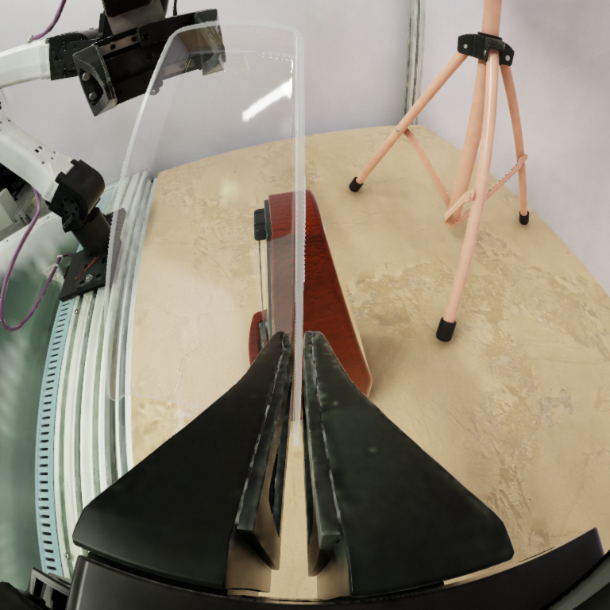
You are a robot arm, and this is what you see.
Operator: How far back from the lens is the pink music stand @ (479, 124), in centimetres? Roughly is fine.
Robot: 26 centimetres
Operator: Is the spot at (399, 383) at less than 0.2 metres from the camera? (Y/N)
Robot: N
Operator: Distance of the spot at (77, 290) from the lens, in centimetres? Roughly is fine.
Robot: 39 centimetres
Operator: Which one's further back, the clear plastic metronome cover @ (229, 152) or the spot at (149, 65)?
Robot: the spot at (149, 65)
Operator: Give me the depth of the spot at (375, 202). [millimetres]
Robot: 473 millimetres
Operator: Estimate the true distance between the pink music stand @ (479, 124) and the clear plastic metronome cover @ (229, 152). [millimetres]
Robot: 320 millimetres
